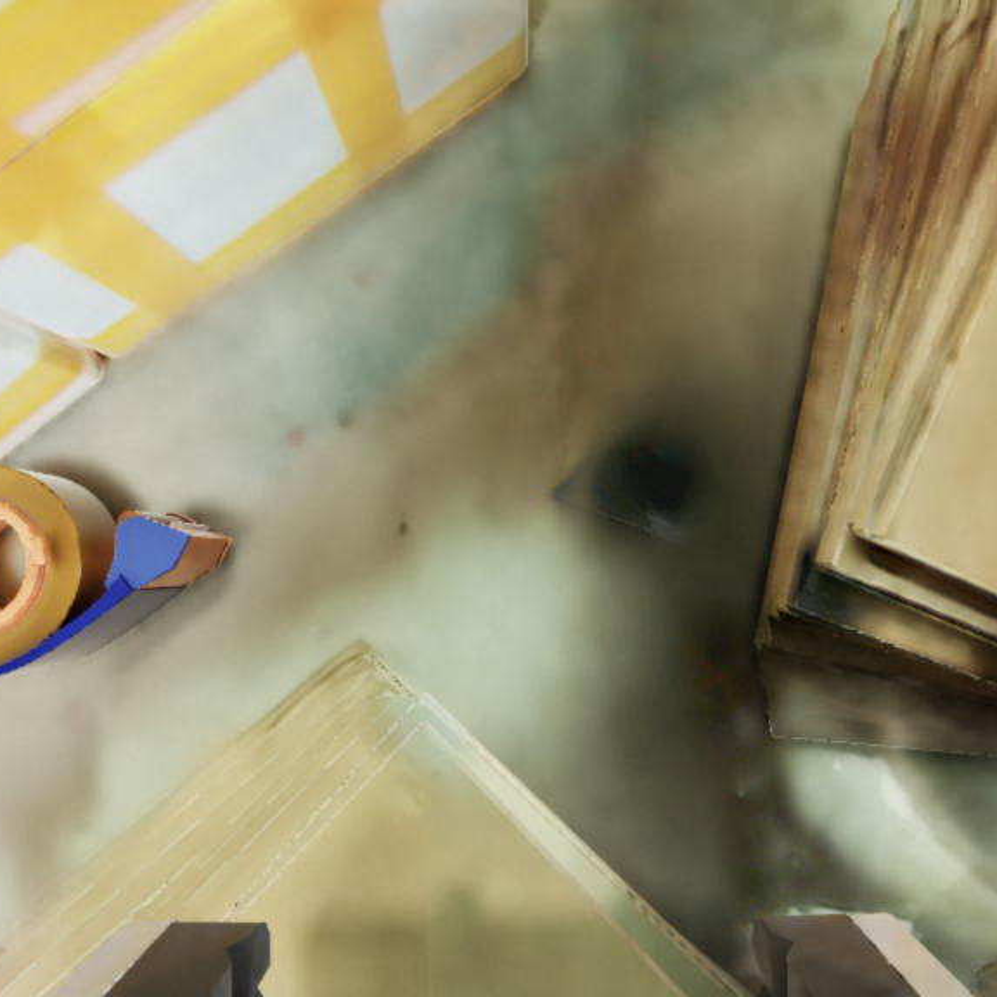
Q1. Starting from the current fingertip position, how should the arm move in the gripper frame to reach the brown cardboard sheets seen at [883, 212]? Round it.
A1. Move 18 centimetres right, 22 centimetres up and 26 centimetres forward.

Q2. Looking at the image, how far left or right of the fingertips is the surface at [897, 402]? Round it.
A2. Roughly 16 centimetres right.

Q3. Do you know how far the fingertips are from the surface at [805, 604]? Round it.
A3. Around 30 centimetres, I'd say.

Q4. how far is the surface at [897, 402] in front of gripper along the direction its pointing
Round it.
A4. 22 centimetres or so.

